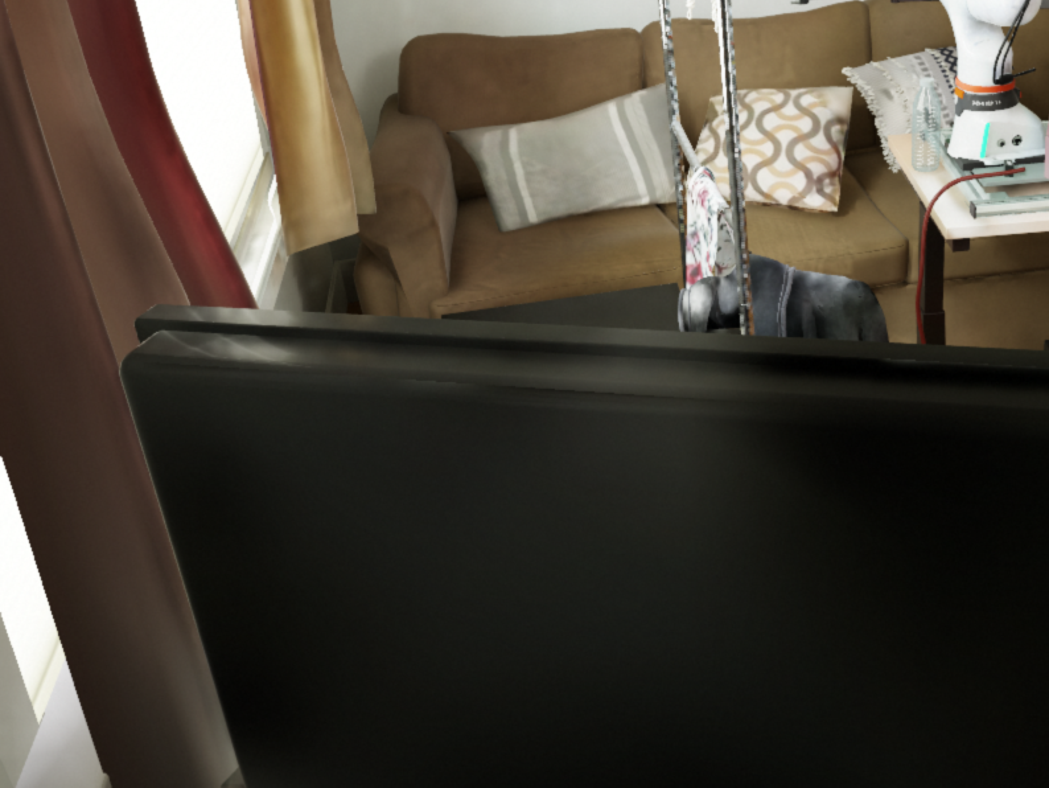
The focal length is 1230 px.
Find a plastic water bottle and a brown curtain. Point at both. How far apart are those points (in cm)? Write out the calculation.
Plastic water bottle: pixel (932, 123), depth: about 263.1 cm
Brown curtain: pixel (328, 189), depth: about 257.9 cm
Offset across the image: about 128.3 cm
Depth offset = 263.1 - 257.9 = 5.2 cm
Distance = sqrt(offset across the image^2 + depth offset^2) = sqrt(128.3^2 + 5.2^2) = 128.4 cm
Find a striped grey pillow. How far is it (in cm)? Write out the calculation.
Location: (579, 172)
Edges: (558, 116), (580, 213)
Size in pixels = sqrt((580 - 558)^2 + (213 - 116)^2) = 99 px
Real size: about 28.5 cm
Depth = focal length * real size / size in pixels = 1230 * 28.5 / 99 = 354.1 cm
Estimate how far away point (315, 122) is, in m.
2.510
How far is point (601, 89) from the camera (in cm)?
356.8
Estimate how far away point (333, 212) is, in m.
2.603
